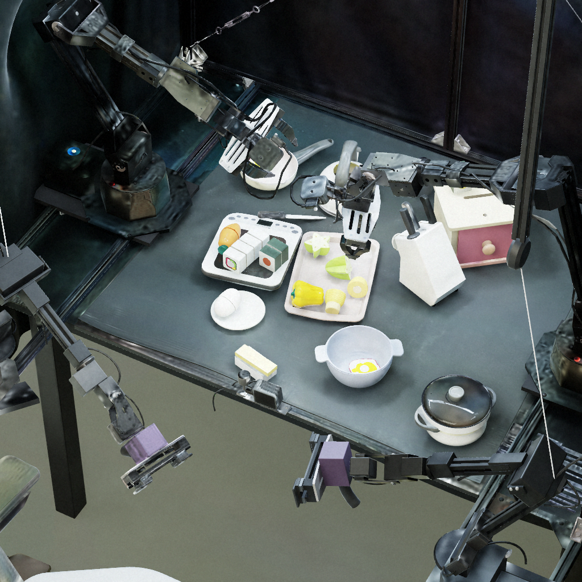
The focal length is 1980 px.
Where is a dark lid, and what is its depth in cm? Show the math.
Pixel: (455, 403)
Edge pixels: (421, 401), (492, 401)
Size in pixels = 492 - 421 = 71 px
Real size: about 12.1 cm
Distance = focal length * real size / size in pixels = 1980 * 12.1 / 71 = 337.4 cm
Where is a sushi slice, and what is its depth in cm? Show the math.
Pixel: (271, 256)
Edge pixels: (259, 252), (281, 264)
Size in pixels = sqrt((281 - 259)^2 + (264 - 252)^2) = 25 px
Real size: about 4.7 cm
Distance = focal length * real size / size in pixels = 1980 * 4.7 / 25 = 372.2 cm
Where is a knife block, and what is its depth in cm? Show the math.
Pixel: (434, 264)
Edge pixels: (399, 275), (454, 252)
Size in pixels = sqrt((454 - 399)^2 + (275 - 252)^2) = 60 px
Real size: about 11.5 cm
Distance = focal length * real size / size in pixels = 1980 * 11.5 / 60 = 379.5 cm
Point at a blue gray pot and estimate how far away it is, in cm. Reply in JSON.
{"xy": [344, 349], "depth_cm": 356.1}
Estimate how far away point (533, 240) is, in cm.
377.2
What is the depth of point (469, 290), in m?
3.680
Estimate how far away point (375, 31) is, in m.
3.849
